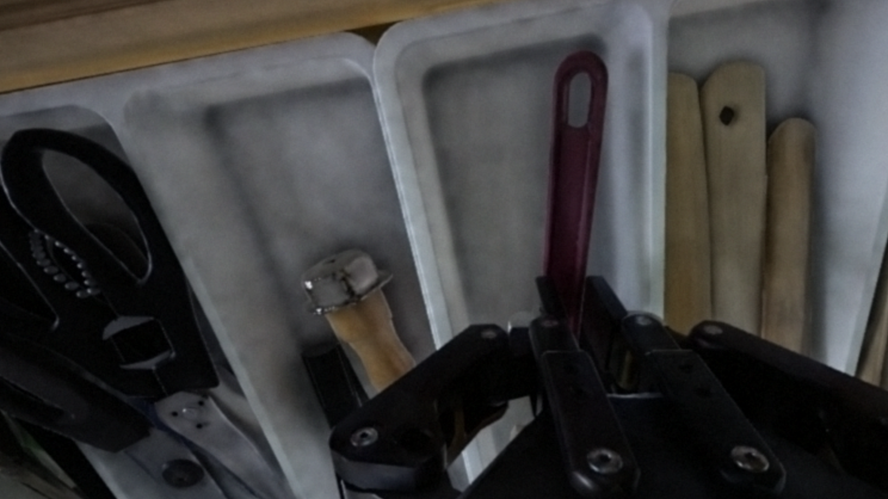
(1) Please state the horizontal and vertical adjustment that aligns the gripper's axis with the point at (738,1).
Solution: Aligning the claw with the point at (738,1) in the tool frame takes 6.8 cm to the right and 10.7 cm up.
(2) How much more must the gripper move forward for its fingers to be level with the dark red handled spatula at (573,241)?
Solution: Still 0.7 cm.
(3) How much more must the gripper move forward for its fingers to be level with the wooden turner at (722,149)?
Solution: Still 4.3 cm.
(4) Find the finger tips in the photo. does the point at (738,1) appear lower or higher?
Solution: The point at (738,1) is higher in the photo.
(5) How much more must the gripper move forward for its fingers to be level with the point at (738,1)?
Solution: Still 4.5 cm.
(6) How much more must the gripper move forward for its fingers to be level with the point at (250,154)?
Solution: Still 5.5 cm.
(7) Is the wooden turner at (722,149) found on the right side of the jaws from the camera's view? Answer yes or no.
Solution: yes
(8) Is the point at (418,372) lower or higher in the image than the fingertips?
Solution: The point at (418,372) is lower in the image.
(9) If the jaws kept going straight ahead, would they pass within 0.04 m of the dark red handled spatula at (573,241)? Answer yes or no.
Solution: yes
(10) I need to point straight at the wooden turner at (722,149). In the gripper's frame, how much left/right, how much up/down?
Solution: Shift 7.4 cm to the right and 5.2 cm up.
